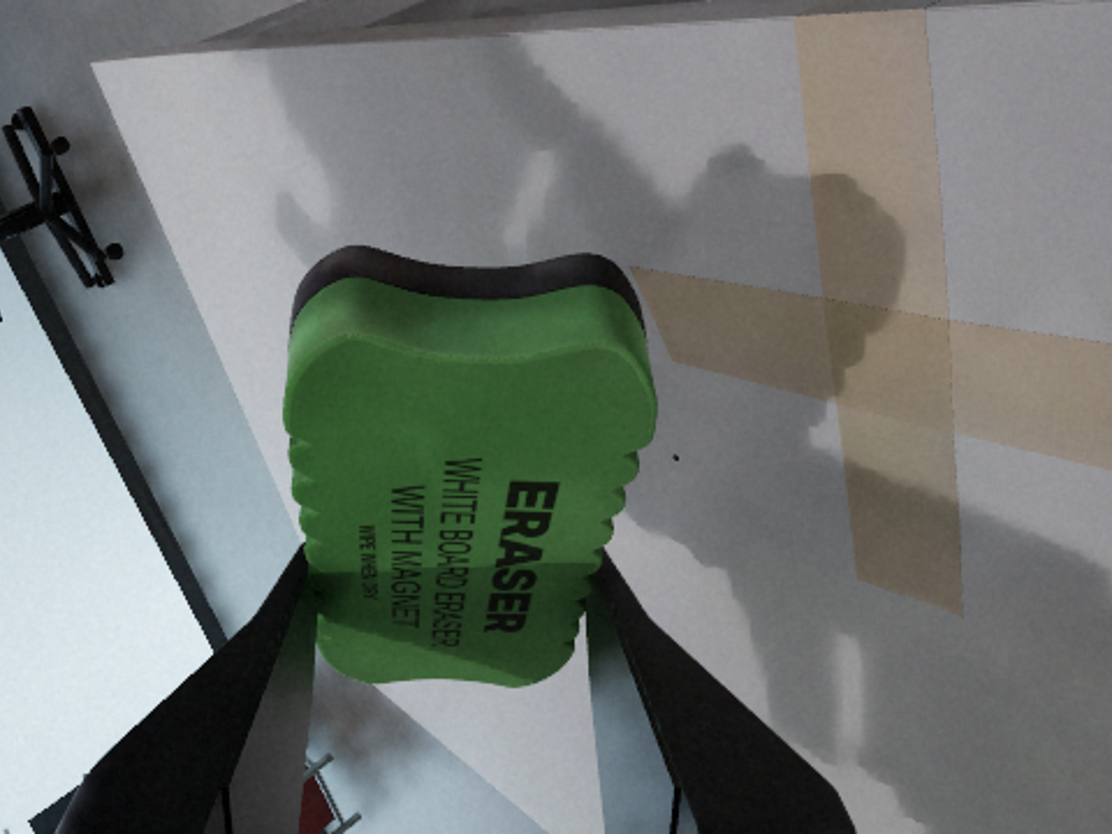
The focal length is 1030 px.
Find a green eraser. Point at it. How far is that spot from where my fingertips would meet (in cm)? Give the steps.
Where the fingertips would meet: pixel (457, 568), depth ≈ 20.6 cm
Green eraser: pixel (452, 450), depth ≈ 15.6 cm
Ahead = object depth - fingertip depth = 15.6 - 20.6 = -5.0 cm
Right of the fingertips ≈ -0.1 cm
Down from the fingertips ≈ -2.5 cm
Total distance = sqrt(ahead^2 + right^2 + down^2) = sqrt((-5.0)^2 + (-0.1)^2 + (-2.5)^2) = 5.6 cm
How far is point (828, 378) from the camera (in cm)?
21.5
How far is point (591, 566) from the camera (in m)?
0.19
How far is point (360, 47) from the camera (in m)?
0.29
